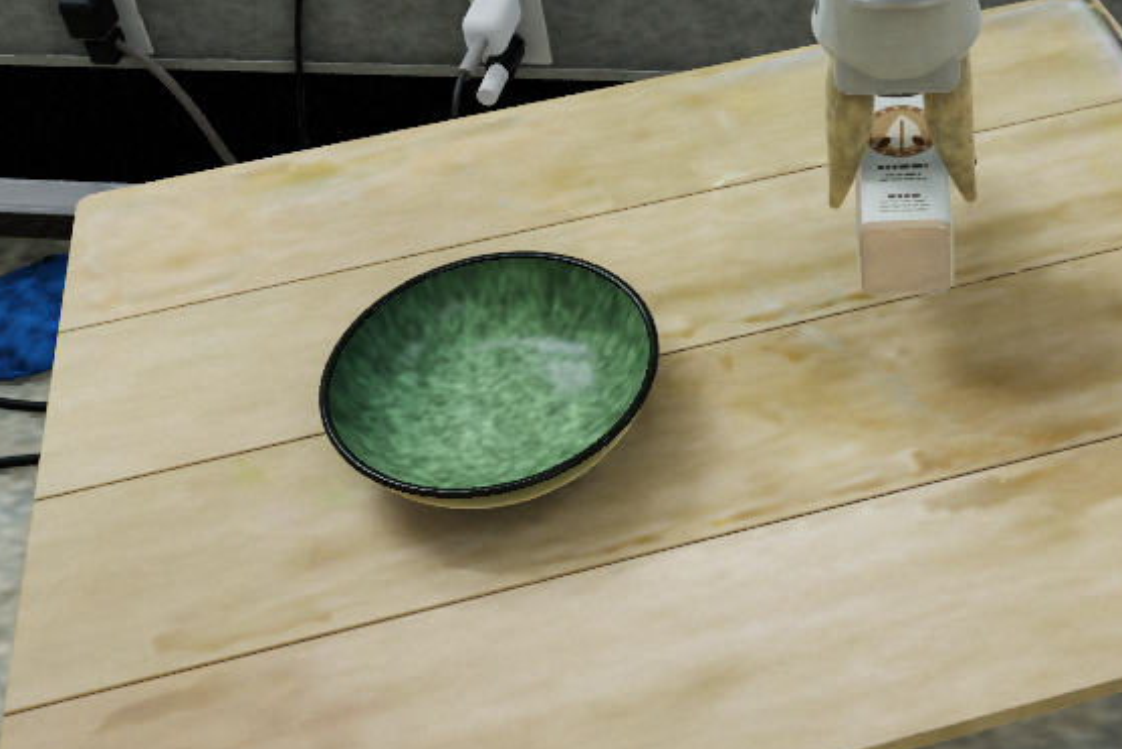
- Before I pick it up, is the green bowl near [491, 372] wider than 0.12 m?
= yes
- distance from the green bowl near [491, 372] to the white charger near [489, 27] (m)?
= 0.48
- Given the green bowl near [491, 372] and the white charger near [489, 27], return the one farther from the camera.
= white charger
